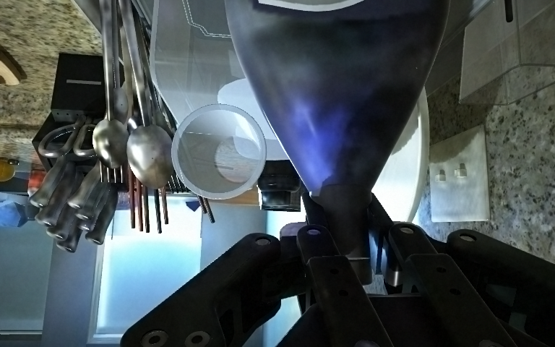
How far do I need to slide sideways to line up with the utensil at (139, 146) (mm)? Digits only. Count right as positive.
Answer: -157
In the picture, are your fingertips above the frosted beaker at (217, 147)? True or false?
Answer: False.
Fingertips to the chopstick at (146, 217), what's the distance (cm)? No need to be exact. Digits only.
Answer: 33
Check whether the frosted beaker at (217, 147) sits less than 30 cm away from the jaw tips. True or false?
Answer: True.
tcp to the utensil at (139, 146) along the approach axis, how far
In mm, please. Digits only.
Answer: 173
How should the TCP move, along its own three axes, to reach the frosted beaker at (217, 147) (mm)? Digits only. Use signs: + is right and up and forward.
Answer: [-88, -22, 204]
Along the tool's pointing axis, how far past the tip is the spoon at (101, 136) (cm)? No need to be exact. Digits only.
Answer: 17
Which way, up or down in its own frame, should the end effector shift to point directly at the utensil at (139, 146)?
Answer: down
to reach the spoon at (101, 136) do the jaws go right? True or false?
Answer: False.
